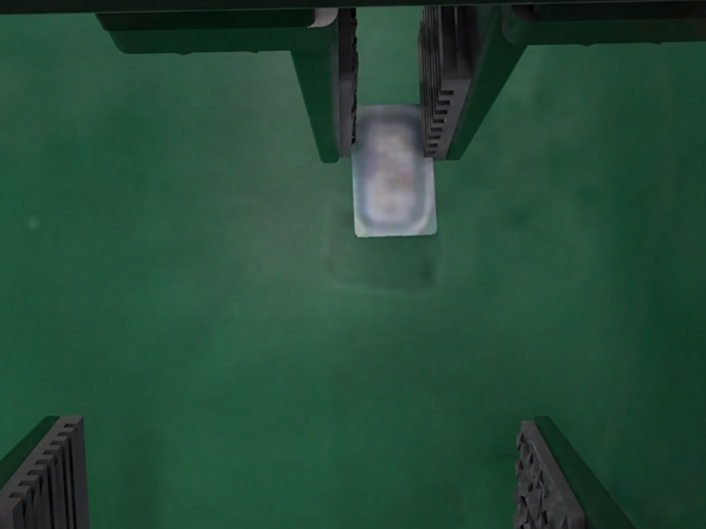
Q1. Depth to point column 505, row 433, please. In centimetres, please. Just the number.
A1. 25.7

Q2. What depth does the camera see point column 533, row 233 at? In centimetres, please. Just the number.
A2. 25.7

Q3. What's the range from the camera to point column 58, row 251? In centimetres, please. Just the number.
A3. 25.5

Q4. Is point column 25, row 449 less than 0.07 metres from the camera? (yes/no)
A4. No

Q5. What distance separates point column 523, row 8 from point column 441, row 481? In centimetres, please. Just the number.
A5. 17.6

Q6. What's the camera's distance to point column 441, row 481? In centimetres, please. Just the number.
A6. 25.6

